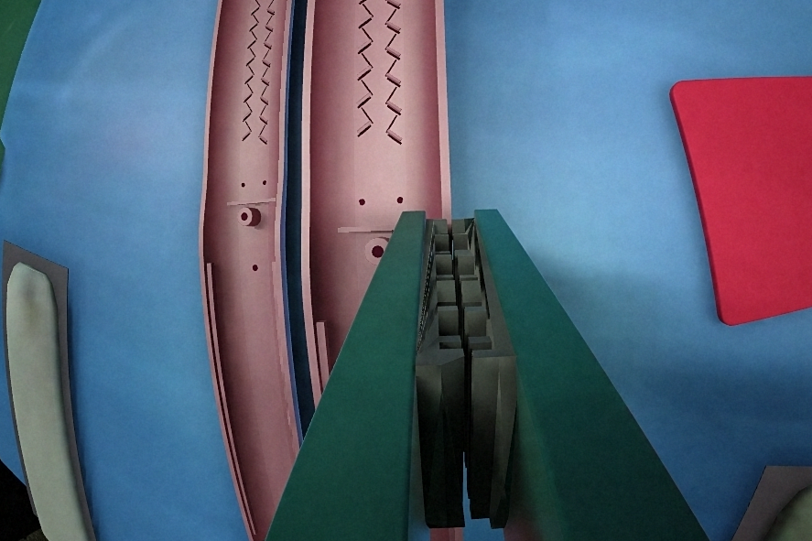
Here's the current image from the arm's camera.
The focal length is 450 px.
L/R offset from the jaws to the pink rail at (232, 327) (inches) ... left: 2.6
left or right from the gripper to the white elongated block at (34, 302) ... left
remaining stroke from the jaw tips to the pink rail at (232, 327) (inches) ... 1.5
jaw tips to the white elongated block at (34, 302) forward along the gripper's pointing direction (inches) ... 1.8
